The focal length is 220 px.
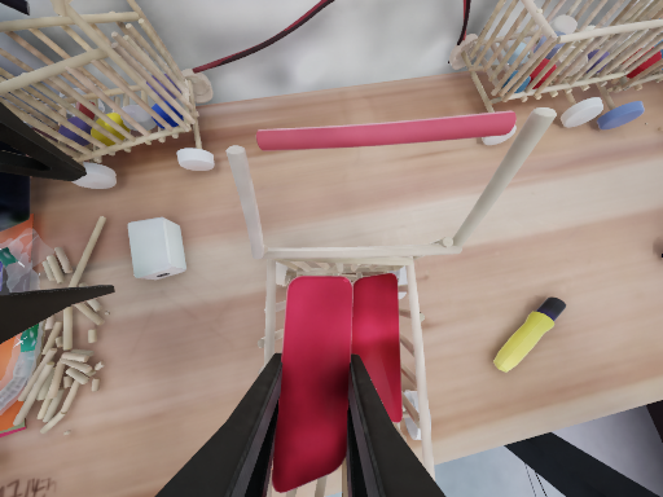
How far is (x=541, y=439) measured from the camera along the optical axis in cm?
31.2

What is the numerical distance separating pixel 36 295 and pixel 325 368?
128 mm

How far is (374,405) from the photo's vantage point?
65 mm

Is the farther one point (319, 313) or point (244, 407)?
point (319, 313)

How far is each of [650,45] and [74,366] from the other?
556mm

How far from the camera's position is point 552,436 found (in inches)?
12.30

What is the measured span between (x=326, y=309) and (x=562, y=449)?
0.444 metres

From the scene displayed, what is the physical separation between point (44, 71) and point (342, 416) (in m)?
0.248

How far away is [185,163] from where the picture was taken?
20.4 centimetres

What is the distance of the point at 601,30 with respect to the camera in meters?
0.165

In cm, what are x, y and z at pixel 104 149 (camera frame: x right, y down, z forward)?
(-19.6, -8.5, 18.6)

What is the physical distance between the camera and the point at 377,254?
93mm

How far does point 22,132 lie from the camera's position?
108 millimetres

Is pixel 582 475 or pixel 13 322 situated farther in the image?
pixel 582 475

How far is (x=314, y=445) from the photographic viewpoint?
0.077m

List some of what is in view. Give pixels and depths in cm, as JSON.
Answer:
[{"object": "packaging", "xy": [36, 250], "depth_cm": 19.5}, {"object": "red-topped block", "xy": [315, 343], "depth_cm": 8.4}, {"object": "stick cart", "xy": [415, 399], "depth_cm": 16.8}]

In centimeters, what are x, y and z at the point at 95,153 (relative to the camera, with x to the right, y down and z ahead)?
(-20.4, -8.2, 18.7)

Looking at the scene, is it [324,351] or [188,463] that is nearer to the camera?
[188,463]
